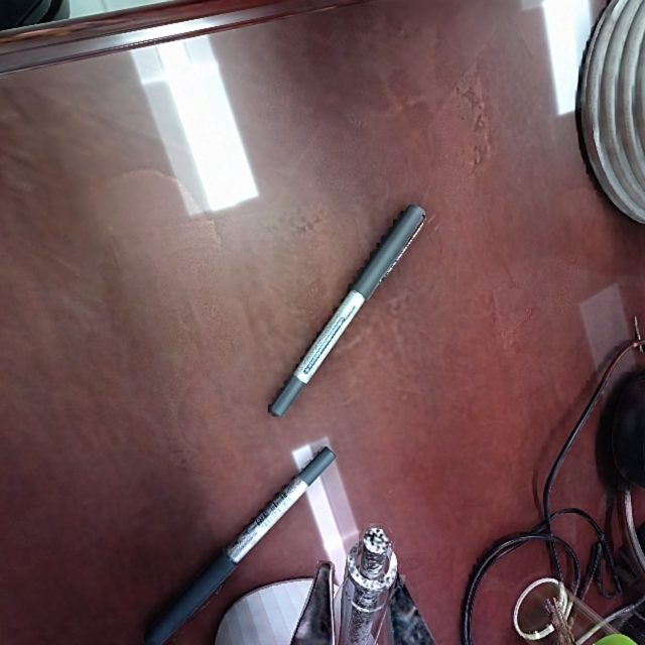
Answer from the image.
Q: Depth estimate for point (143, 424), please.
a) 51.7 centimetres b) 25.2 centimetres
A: b
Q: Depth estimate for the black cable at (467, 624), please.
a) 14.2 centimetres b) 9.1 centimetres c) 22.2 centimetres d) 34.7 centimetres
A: d
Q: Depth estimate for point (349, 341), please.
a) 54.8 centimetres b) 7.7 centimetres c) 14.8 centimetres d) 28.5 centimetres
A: d
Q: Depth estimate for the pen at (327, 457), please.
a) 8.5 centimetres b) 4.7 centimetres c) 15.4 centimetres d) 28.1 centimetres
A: d
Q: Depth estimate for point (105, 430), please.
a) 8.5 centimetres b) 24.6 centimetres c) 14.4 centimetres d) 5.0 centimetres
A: b
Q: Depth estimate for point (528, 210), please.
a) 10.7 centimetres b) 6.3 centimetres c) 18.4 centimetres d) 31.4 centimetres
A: d
